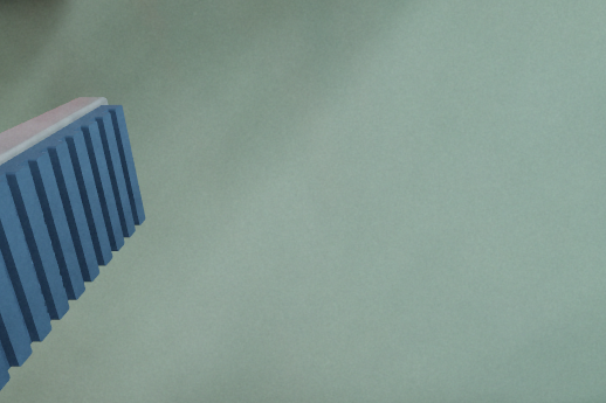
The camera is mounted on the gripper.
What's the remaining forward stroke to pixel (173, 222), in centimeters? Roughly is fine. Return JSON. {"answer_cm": 11}
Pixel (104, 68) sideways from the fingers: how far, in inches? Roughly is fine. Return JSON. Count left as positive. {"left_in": 4}
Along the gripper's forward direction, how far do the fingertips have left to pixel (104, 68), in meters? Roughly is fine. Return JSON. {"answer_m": 0.13}
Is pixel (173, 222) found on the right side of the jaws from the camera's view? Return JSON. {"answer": false}
